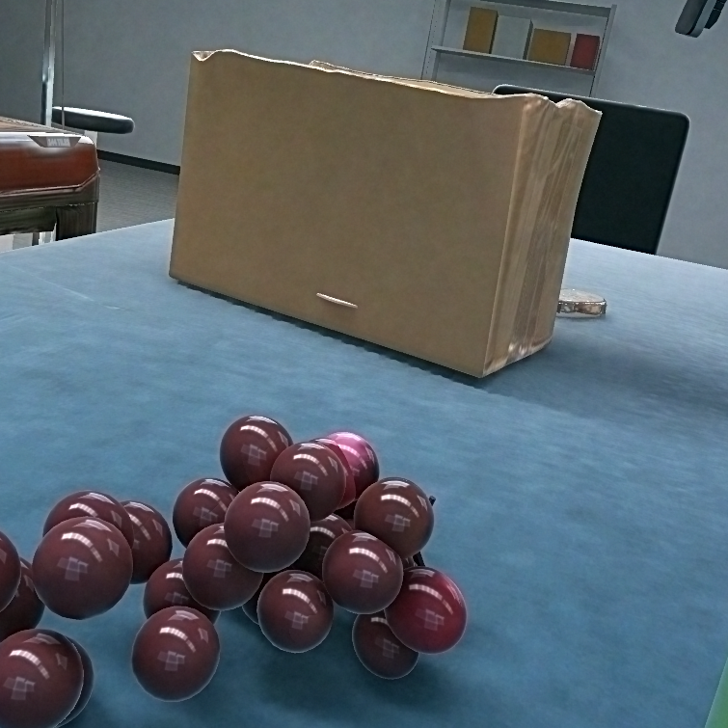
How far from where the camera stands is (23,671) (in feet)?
0.473

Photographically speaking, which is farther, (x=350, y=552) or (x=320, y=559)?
(x=320, y=559)

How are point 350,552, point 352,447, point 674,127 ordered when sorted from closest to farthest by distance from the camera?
point 350,552, point 352,447, point 674,127

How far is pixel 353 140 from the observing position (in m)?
0.431

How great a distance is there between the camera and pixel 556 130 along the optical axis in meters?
0.416

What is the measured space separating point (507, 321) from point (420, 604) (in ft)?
0.894

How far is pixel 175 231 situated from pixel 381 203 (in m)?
0.163

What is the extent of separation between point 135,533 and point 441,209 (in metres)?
0.277

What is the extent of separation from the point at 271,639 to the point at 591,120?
37.7cm

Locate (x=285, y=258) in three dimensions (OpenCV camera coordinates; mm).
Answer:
(-49, -66, 479)

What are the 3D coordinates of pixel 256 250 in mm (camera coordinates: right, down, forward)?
(-68, -73, 489)

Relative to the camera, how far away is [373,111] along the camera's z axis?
41.9cm

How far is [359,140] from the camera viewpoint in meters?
0.430

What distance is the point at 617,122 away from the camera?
170.6 cm

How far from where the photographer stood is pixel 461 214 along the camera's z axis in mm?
412

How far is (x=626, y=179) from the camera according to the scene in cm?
173.6

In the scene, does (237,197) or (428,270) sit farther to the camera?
(237,197)

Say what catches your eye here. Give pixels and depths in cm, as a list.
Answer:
- brown cardboard box (390, 223): 43.5 cm
- dark red grapes (337, 522): 21.2 cm
